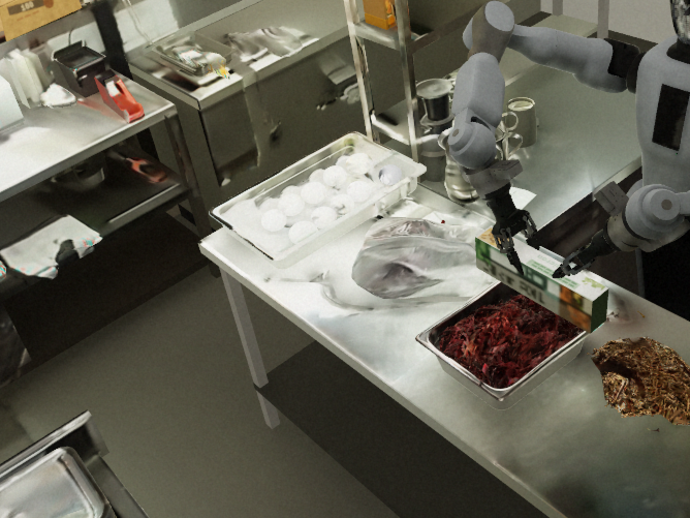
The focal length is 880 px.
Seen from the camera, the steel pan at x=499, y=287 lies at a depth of 2.11m.
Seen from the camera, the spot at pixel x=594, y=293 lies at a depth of 1.79m.
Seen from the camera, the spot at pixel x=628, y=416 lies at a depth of 1.87m.
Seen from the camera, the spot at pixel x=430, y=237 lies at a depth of 2.21m.
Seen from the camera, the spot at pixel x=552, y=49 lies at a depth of 2.05m.
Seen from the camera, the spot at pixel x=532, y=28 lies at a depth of 2.07m.
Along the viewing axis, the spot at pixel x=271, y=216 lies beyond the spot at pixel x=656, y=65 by 0.56m.
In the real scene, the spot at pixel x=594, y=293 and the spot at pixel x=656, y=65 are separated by 0.58m, point to point.
